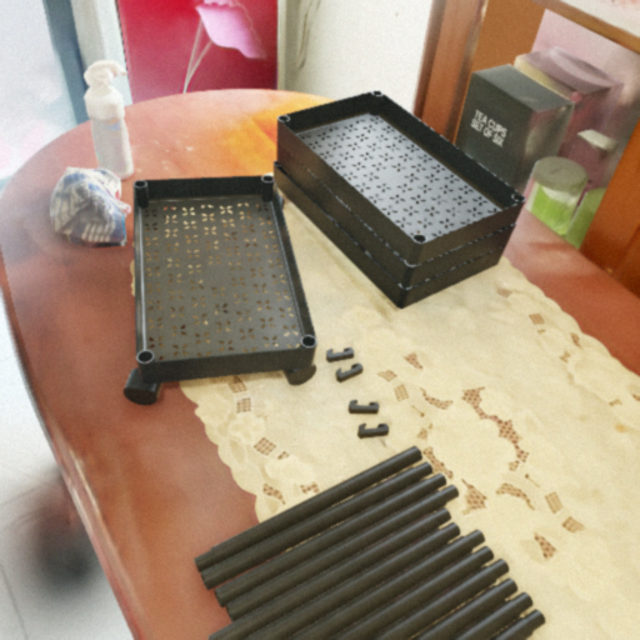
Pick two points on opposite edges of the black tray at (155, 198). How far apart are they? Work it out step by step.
Actual span ≈ 19.7 cm
Edge pixels: (135, 292), (302, 286)
Span in the image = √((302 - 135)² + (292 - 286)²) = 167 px
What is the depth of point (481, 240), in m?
0.829
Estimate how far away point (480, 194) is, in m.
0.889
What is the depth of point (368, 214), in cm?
81.2
